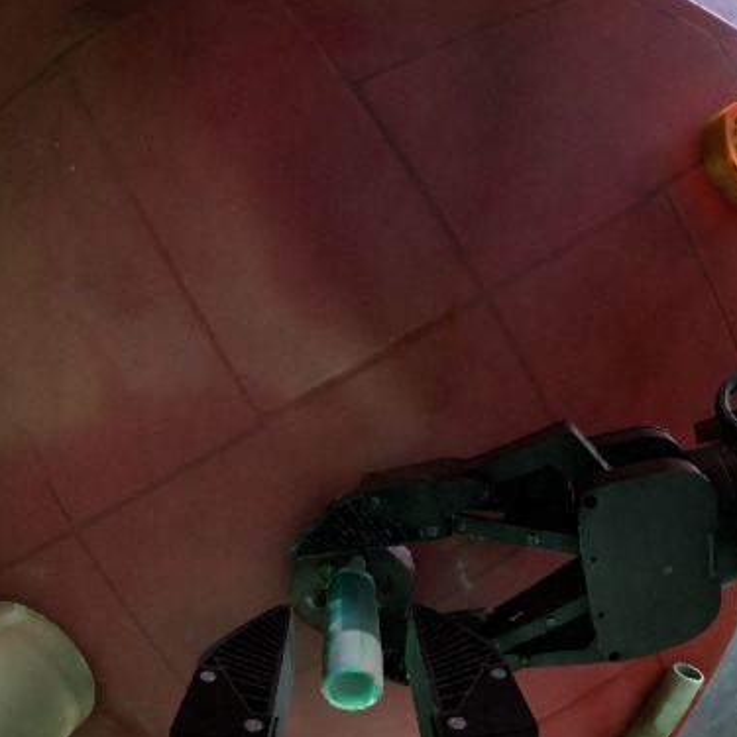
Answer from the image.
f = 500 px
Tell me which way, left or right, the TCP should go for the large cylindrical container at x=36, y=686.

Left

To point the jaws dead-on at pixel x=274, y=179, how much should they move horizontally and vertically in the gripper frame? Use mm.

29mm left / 181mm up

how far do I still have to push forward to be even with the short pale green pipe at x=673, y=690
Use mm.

41mm

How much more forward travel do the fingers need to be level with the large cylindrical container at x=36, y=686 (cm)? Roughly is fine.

2cm

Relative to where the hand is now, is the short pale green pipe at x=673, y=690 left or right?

Right

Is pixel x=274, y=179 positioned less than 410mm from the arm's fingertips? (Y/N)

Y

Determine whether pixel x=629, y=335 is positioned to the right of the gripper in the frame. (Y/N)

Y

